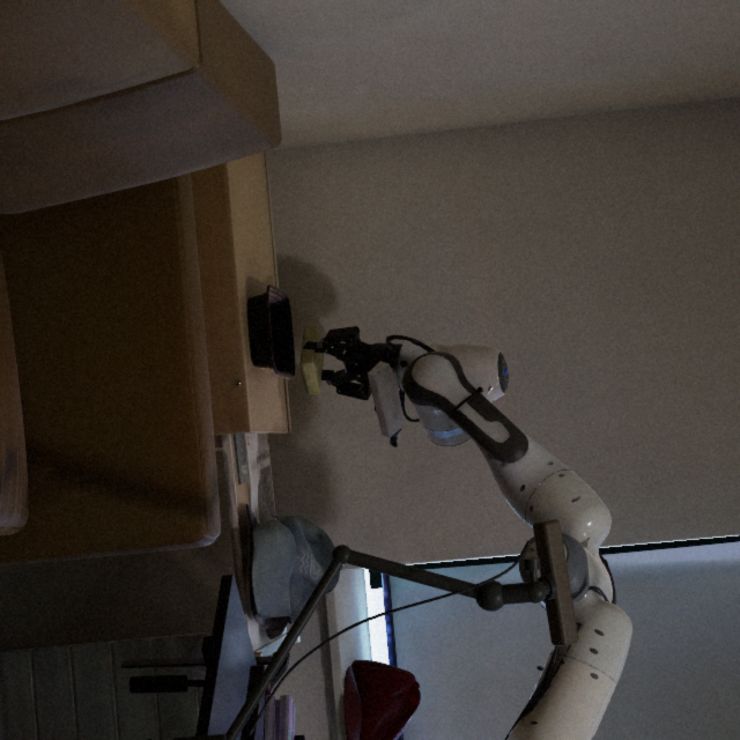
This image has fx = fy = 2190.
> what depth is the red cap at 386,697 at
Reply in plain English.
Maybe 4.00 meters.
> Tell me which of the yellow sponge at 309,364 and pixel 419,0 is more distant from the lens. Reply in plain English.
The yellow sponge at 309,364 is deeper.
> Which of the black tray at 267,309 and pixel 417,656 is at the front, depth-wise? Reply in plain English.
That's the black tray at 267,309.
